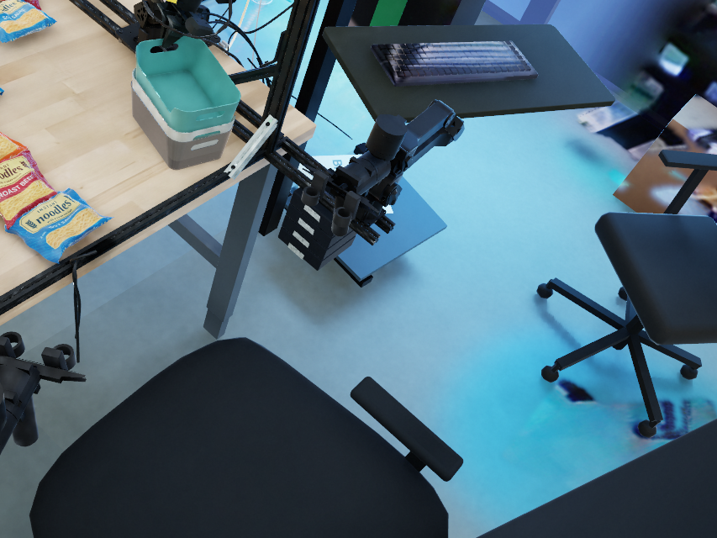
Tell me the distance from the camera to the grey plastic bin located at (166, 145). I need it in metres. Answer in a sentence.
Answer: The camera is 1.48 m from the grey plastic bin located at (166, 145).
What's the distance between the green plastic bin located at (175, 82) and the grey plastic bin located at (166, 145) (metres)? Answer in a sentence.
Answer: They're about 0.15 m apart.
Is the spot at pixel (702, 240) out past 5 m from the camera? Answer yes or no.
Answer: No.
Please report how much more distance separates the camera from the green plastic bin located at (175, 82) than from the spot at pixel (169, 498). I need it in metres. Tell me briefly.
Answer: 0.24 m.
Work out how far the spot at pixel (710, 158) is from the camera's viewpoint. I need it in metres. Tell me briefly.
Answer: 2.46 m.
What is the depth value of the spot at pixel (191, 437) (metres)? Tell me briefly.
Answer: About 1.39 m.
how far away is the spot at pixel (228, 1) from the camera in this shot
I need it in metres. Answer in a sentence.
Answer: It's roughly 1.39 m from the lens.
